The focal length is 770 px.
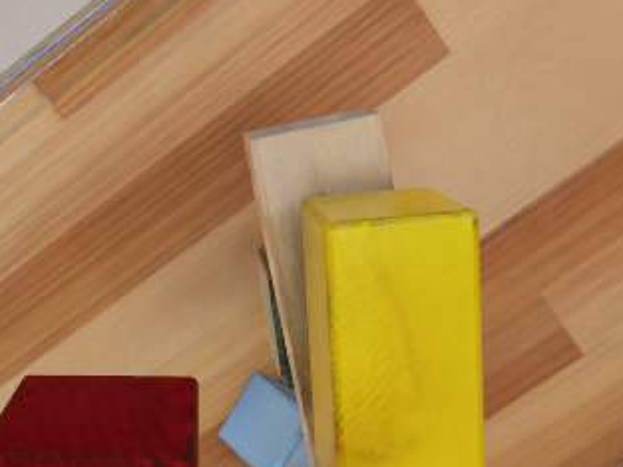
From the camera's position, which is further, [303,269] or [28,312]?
[28,312]

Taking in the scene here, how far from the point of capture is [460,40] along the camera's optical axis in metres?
0.264

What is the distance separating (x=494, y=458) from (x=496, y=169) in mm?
111

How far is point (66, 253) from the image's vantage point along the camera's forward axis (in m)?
0.261

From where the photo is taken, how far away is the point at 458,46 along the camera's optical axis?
10.40 inches

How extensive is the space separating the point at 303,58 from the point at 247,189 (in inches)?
1.89

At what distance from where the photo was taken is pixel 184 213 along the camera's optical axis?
0.264 m

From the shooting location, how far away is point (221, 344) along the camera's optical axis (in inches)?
10.94

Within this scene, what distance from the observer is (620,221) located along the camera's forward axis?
0.946 ft

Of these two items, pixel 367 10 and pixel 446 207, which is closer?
pixel 446 207

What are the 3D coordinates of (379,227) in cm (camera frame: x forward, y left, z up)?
(14.2, -1.2, 0.1)

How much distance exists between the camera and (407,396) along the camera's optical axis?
0.490 ft

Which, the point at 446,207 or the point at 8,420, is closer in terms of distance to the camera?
the point at 8,420

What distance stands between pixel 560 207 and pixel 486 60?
59 mm

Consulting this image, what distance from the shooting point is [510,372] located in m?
0.297

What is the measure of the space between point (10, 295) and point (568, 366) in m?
0.204

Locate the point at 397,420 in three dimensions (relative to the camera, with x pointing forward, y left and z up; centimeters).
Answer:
(15.0, -1.6, -3.5)
